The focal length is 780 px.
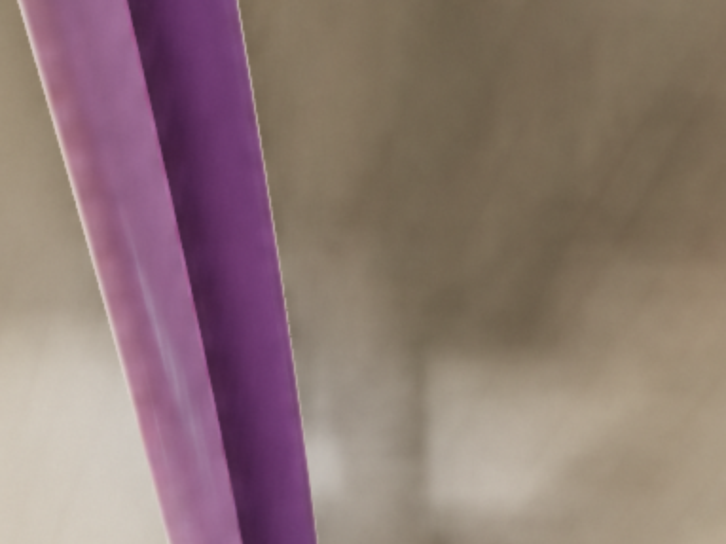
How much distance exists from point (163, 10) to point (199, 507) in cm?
2.2

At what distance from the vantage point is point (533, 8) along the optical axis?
6.5 centimetres

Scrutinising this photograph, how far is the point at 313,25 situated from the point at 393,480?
4.5 centimetres

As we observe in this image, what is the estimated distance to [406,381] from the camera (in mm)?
76

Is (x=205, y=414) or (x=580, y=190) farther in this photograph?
(x=580, y=190)

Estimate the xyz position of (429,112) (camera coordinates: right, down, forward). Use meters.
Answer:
(0.006, -0.013, 0.067)

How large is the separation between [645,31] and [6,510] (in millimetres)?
79

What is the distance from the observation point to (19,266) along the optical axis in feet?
0.24

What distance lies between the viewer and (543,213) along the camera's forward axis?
0.07 meters

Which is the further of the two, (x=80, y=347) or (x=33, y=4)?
(x=80, y=347)

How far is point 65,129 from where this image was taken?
2.9 cm

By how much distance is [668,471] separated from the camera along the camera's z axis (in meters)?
0.08

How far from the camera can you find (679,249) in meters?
0.07

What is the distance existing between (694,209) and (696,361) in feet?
0.05

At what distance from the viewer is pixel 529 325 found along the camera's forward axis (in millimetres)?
74

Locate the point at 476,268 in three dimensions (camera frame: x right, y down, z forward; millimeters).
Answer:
(10, 0, 72)

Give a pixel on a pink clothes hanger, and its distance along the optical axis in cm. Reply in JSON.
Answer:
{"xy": [201, 304], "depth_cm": 3.7}
